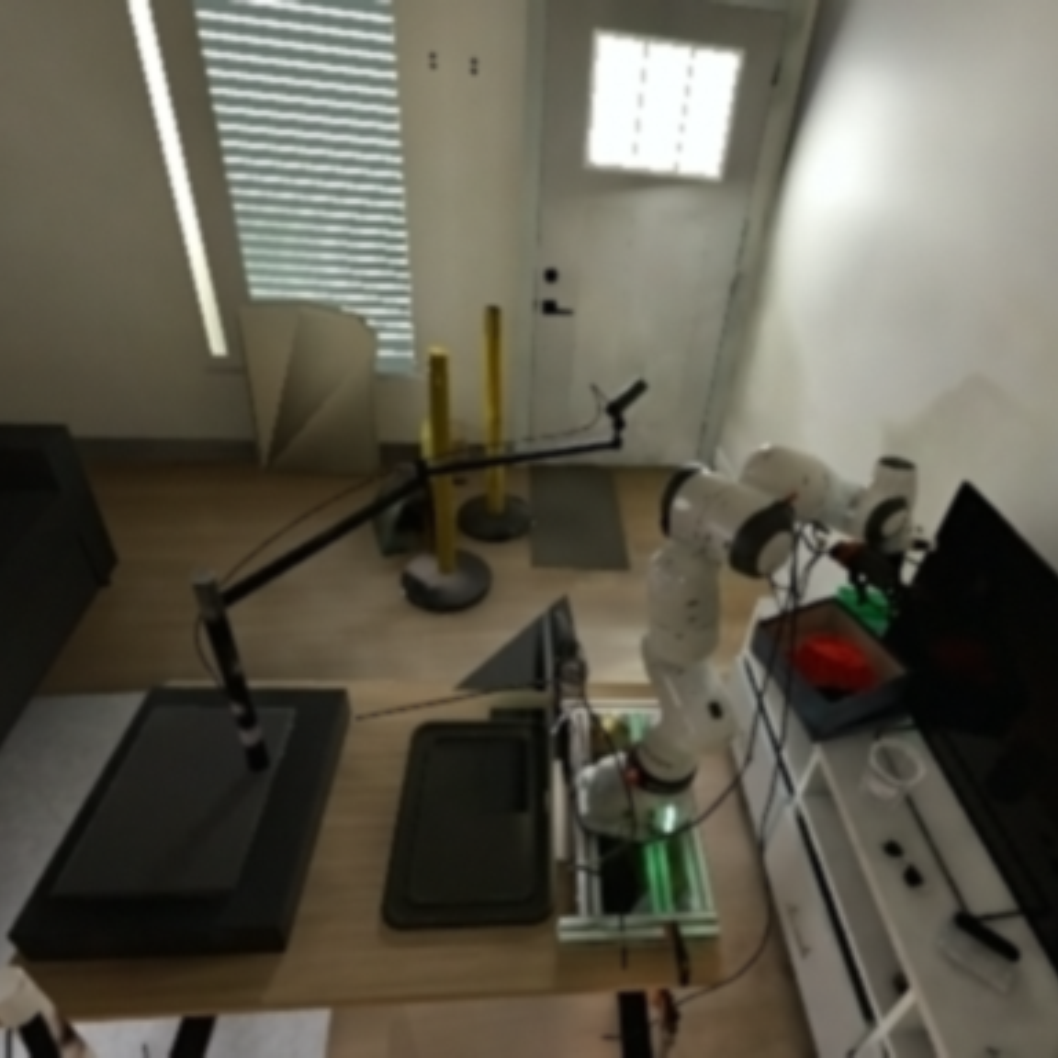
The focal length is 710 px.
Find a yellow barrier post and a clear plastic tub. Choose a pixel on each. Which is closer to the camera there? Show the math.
Yellow barrier post: pixel (455, 582), depth ≈ 286.1 cm
Clear plastic tub: pixel (905, 767), depth ≈ 161.7 cm
Comparison: 161.7 < 286.1
Closer: clear plastic tub
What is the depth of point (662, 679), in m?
1.17
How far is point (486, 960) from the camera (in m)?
1.17
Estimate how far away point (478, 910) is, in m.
1.23
